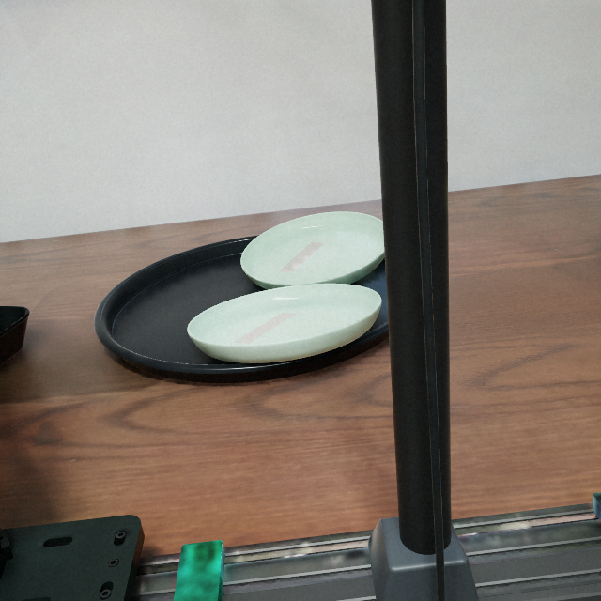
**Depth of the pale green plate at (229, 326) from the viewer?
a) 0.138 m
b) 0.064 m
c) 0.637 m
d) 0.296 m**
c

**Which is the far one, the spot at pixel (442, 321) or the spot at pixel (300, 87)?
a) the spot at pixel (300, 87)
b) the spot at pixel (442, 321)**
a

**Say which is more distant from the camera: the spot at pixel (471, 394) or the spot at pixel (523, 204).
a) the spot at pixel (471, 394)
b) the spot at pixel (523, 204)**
b

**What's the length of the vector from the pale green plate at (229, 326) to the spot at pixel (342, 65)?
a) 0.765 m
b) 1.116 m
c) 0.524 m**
c

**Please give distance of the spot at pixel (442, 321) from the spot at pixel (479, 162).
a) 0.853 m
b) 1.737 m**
a

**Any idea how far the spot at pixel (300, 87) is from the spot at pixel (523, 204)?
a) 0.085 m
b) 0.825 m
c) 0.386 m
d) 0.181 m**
c

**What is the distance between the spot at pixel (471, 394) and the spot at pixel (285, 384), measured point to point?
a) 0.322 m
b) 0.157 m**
b

